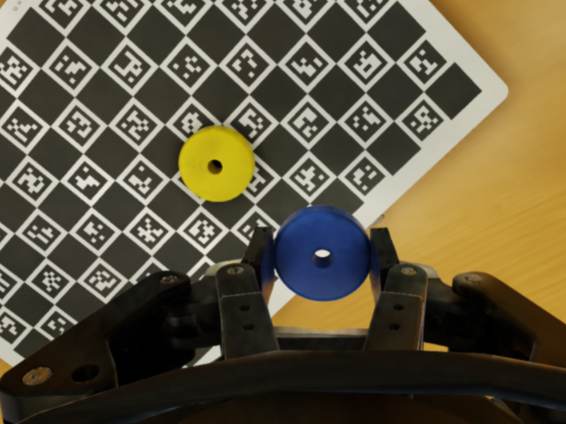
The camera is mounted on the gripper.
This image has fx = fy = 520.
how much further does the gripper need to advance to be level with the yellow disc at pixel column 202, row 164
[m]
About 0.05 m
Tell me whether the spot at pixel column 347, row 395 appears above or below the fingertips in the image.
Below
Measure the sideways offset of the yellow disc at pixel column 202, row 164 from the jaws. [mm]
Left: 59 mm
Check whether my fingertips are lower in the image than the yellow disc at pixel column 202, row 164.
Yes
